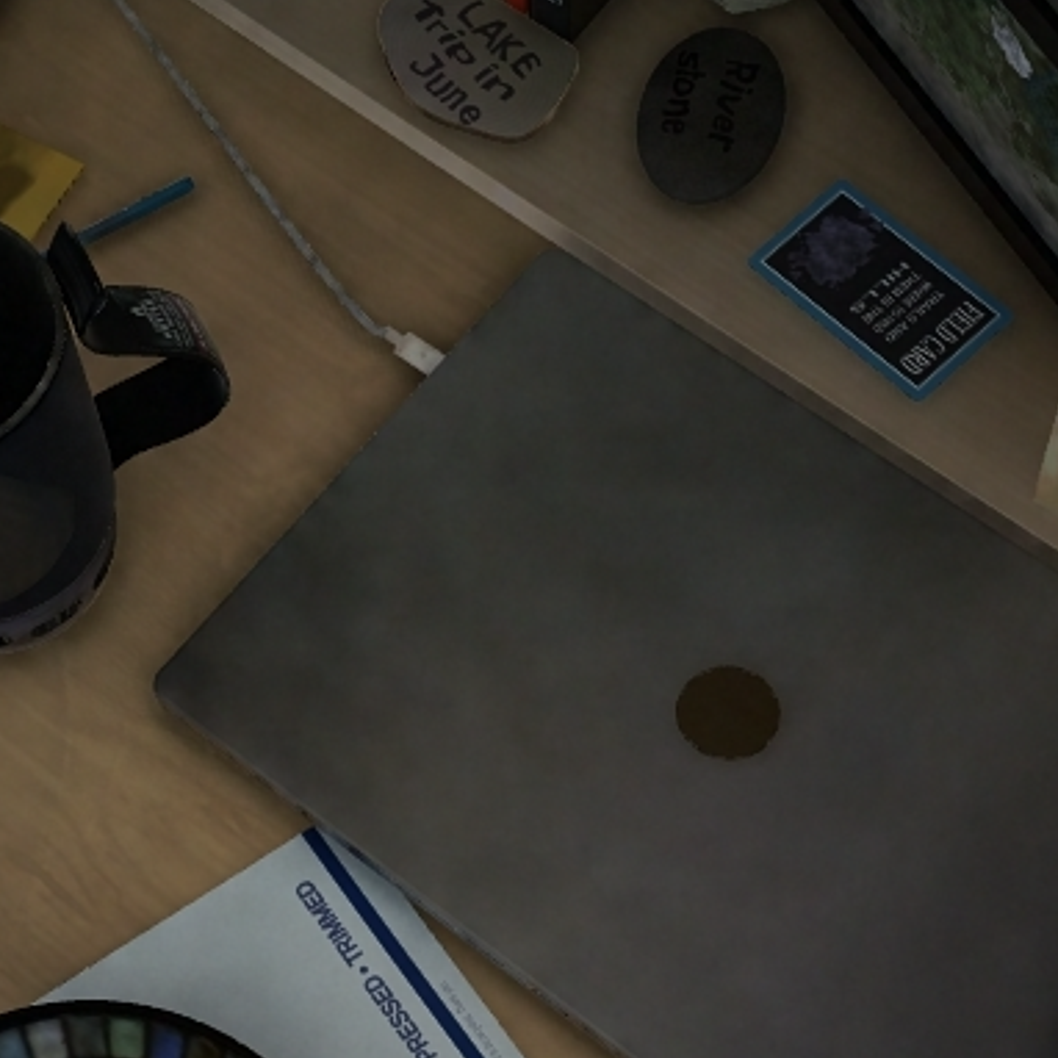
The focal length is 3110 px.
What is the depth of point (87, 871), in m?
1.172
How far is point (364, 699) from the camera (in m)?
1.168
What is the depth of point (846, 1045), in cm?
108.8
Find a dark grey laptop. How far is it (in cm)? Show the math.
Position in the image: (718, 818)
Edges: (532, 993), (922, 484)
Size in pixels = sqrt((922 - 532)^2 + (993 - 484)^2) = 641 px
Physical size ≈ 24.8 cm
Distance = focal length * physical size / size in pixels = 3110 * 24.8 / 641 = 120.3 cm
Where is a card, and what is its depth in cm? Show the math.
Position in the image: (909, 297)
Edges: (794, 218), (967, 360)
Size in pixels = sqrt((967 - 794)^2 + (360 - 218)^2) = 224 px
Physical size ≈ 9.0 cm
Distance = focal length * physical size / size in pixels = 3110 * 9.0 / 224 = 125.0 cm
